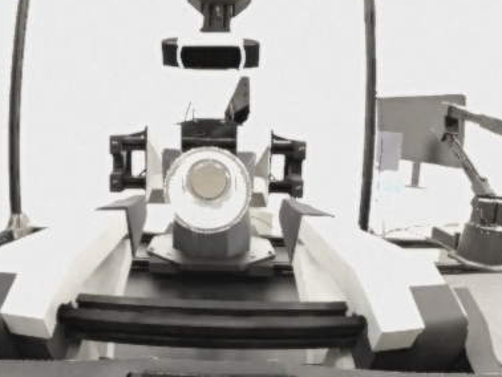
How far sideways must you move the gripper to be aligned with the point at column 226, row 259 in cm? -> right by 1.4
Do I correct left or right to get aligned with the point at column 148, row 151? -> left
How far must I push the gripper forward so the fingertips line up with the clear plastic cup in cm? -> 5.9
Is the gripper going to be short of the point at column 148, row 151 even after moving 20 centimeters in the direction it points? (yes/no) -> No
